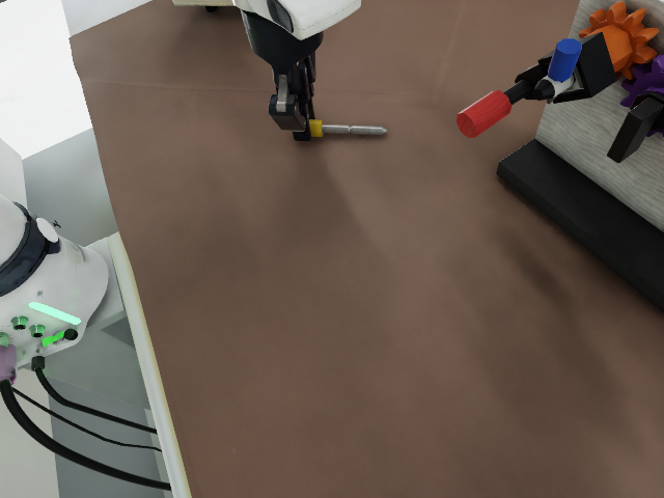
**depth of the blue octagonal cylinder @ 565,55
In centimetres, please. Format: JSON**
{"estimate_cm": 29.0}

**How much distance lies between the pinion @ 621,50 and the black crank @ 642,119, point to point? In centimetres, please. Format: JSON**
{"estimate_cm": 5.3}

**How far from the camera would you say the black crank @ 642,119 is? In centimetres, please. Format: JSON**
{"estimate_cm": 30.2}

